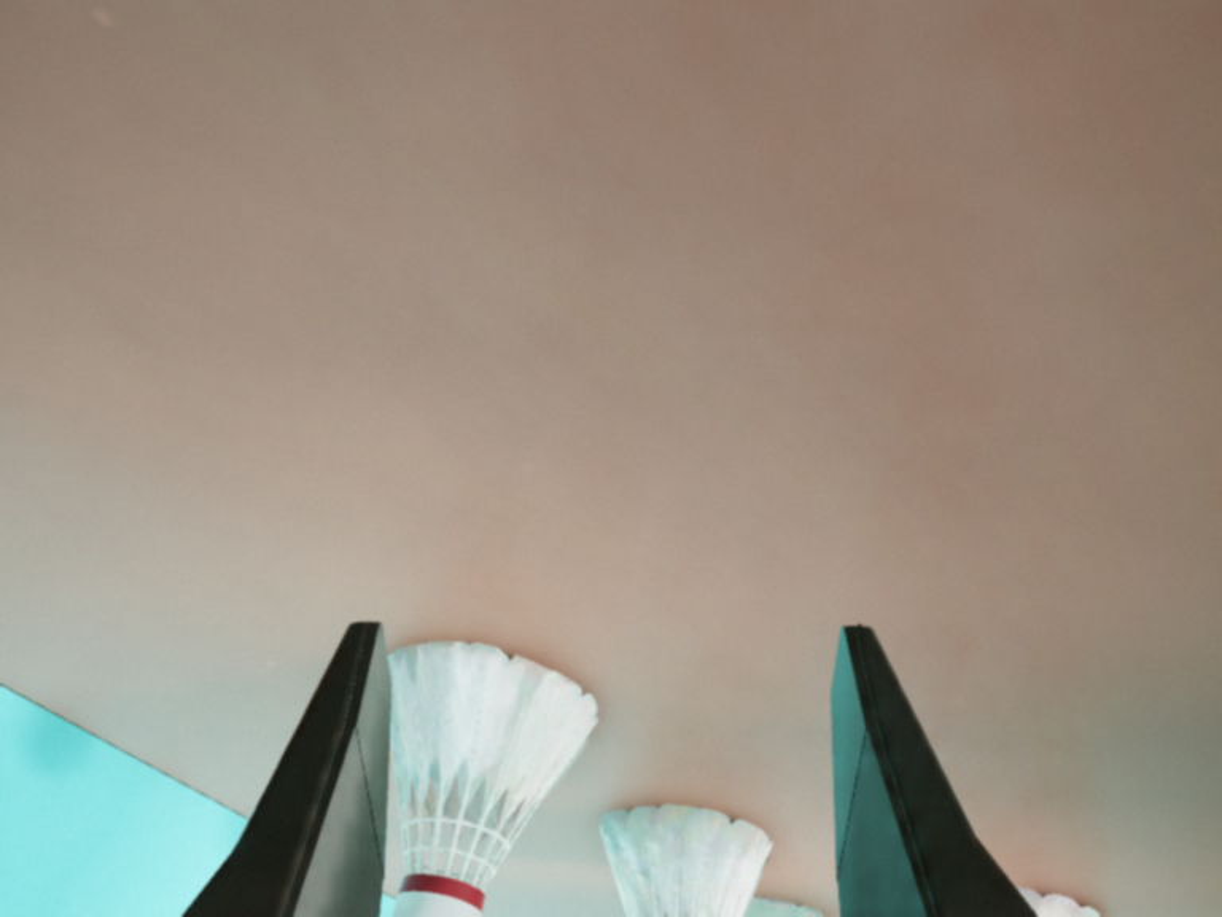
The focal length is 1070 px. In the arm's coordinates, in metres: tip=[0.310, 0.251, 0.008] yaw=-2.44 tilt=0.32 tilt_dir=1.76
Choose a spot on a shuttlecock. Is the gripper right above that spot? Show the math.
Shuttlecock: pixel (452, 725)
Spot straight below the gripper: (690, 265)
Error right in the picture ≈ -0.051 m
Error up in the picture ≈ -0.145 m
Picture right, in the arm's axes = (cos(yaw), sin(yaw)) = (cos(-2.44), sin(-2.44)) = (-0.764, -0.645)
Picture up, in the arm's axes = (-sin(yaw), cos(yaw)) = (0.645, -0.764)
Move = error right × picture right + error up × picture up = -0.051 × (-0.764, -0.645) + (-0.145) × (0.645, -0.764) = (-0.055, 0.144) m
Goal = tip + move = (0.310, 0.251) + (-0.055, 0.144) = (0.255, 0.395) m
Distance to move = √((-0.055)² + 0.144²) = 0.154 m
Lined up (within 0.02 m)? 0.154 ≥ 0.02, so no
